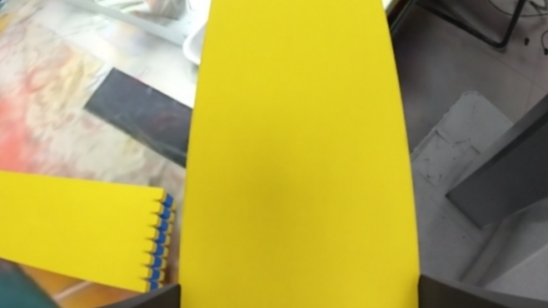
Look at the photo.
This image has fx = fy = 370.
In the photo, does the dark grey strip at (157, 119) appear to the left of the hand? Return a boolean. True
How far in front of the end effector tip, along its axis, is the dark grey strip at (157, 119)? Answer in a sentence. Measured along the approach axis, the fingertips are short of the dark grey strip at (157, 119) by 21.8 cm.
